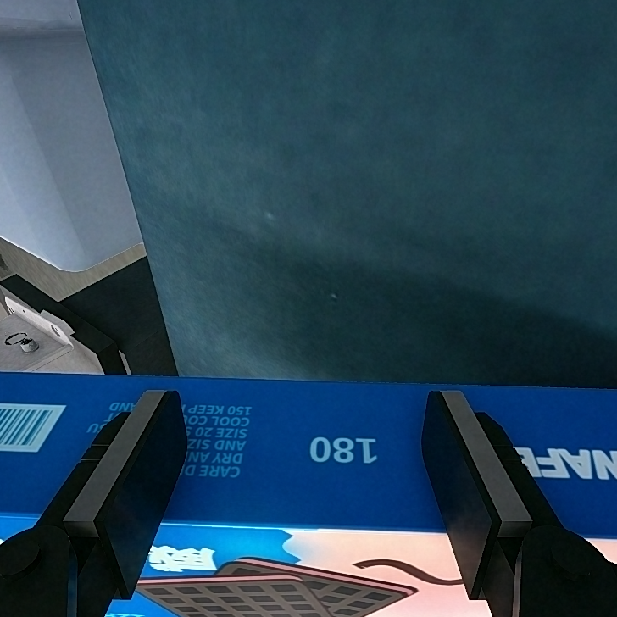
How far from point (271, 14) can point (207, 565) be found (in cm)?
18.9

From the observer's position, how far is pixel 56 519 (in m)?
0.07

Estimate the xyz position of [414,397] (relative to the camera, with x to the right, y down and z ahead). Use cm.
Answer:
(3.2, 2.7, 12.0)

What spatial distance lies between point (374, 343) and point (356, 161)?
96 mm

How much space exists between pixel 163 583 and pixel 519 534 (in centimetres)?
10.7

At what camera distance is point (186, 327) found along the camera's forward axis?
0.34 m

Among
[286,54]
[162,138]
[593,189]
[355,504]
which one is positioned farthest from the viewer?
[162,138]

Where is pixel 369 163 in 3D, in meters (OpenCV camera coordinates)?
(0.025, -0.059, 0.164)

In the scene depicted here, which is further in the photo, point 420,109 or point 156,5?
point 156,5

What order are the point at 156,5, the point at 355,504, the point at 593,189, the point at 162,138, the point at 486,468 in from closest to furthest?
the point at 486,468, the point at 355,504, the point at 593,189, the point at 156,5, the point at 162,138

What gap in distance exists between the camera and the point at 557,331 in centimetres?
15.5

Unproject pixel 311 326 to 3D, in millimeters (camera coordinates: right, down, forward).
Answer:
(2, 11, 240)

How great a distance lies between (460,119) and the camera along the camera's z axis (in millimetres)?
136

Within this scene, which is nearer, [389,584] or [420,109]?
[389,584]

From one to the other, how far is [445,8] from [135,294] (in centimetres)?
50.9

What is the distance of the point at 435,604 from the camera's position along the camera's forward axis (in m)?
0.12

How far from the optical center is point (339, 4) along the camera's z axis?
139 mm

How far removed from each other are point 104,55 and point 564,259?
0.808 feet

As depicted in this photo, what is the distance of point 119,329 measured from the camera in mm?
494

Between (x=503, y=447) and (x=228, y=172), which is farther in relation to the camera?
(x=228, y=172)

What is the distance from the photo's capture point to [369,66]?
0.14 metres

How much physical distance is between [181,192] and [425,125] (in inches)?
6.12

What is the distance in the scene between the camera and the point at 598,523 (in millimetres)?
91
